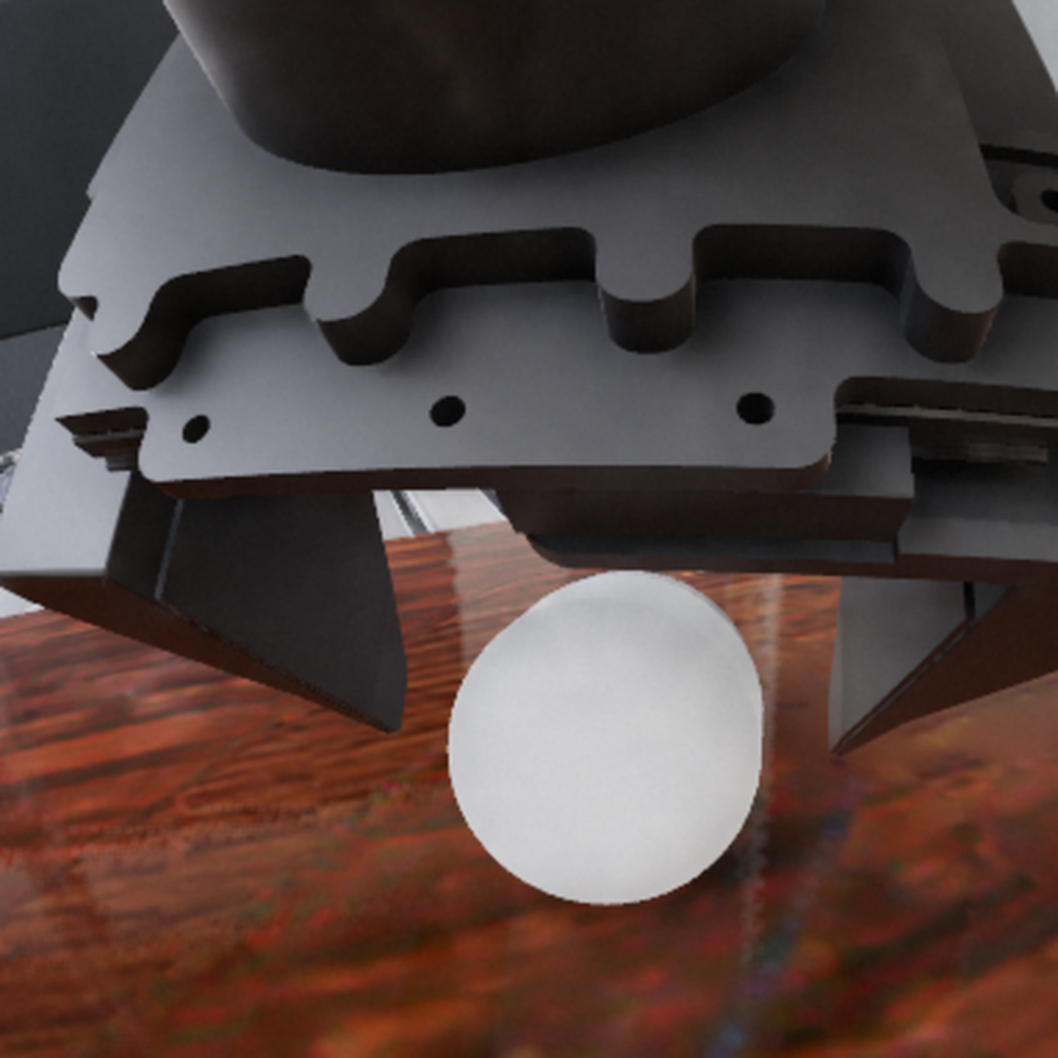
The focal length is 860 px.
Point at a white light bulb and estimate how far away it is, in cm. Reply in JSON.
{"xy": [627, 804], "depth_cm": 10.9}
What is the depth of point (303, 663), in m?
0.116
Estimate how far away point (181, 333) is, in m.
0.061
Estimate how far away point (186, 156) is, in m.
0.062
